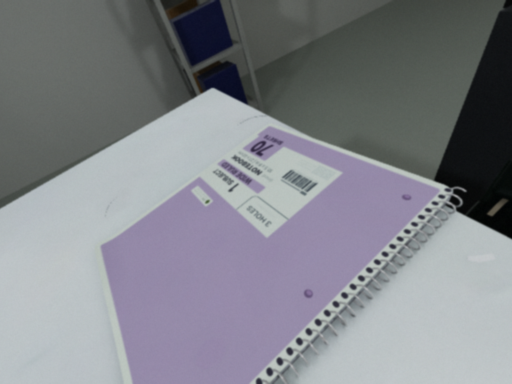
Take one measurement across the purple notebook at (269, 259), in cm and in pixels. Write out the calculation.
True size ~ 26.3 cm
Endpoints: (120, 365), (399, 168)
Size in the image = sqrt((399 - 120)**2 + (365 - 168)**2) = 342 px
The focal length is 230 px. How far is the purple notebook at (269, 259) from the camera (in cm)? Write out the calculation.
Depth = focal length * true size / size in the image = 230 * 26.3 / 342 = 17.7 cm
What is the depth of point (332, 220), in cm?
17.9
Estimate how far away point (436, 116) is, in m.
1.197
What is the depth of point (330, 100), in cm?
164.4
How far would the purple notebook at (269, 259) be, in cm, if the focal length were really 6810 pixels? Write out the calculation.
Depth = focal length * true size / size in the image = 6810 * 26.3 / 342 = 523.7 cm
